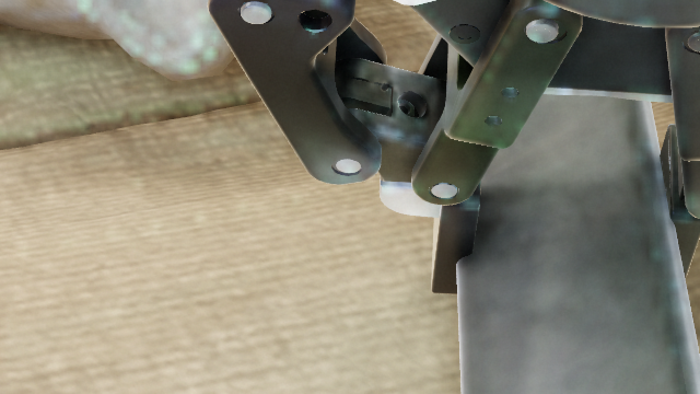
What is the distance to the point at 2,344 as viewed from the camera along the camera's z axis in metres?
0.415

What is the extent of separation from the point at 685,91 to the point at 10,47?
23.4 cm

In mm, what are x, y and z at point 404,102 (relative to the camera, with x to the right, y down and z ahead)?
(10, -18, 391)

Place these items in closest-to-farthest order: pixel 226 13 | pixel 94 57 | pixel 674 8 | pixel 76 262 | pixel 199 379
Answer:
pixel 674 8 < pixel 226 13 < pixel 199 379 < pixel 76 262 < pixel 94 57

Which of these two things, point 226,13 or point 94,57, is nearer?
point 226,13

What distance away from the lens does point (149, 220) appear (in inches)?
18.30

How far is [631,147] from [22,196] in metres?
0.151

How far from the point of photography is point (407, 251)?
1.491 feet

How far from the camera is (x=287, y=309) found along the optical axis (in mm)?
435

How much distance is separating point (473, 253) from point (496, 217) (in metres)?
0.010

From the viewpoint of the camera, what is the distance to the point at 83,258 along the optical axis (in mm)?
445

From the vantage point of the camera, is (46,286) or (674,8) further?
(46,286)

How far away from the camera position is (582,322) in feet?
1.234

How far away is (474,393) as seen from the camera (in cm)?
37.7

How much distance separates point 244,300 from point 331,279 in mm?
20

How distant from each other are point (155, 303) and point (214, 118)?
0.319ft

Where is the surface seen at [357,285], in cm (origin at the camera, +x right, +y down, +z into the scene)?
(0.2, 1.9, 44.4)

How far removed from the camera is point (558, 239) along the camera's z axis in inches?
15.77

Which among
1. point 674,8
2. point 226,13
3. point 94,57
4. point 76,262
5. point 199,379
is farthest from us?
point 94,57

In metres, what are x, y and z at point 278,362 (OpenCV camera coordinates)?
(-0.014, 0.033, 0.422)

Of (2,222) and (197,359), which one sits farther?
(2,222)

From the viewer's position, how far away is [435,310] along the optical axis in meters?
0.440
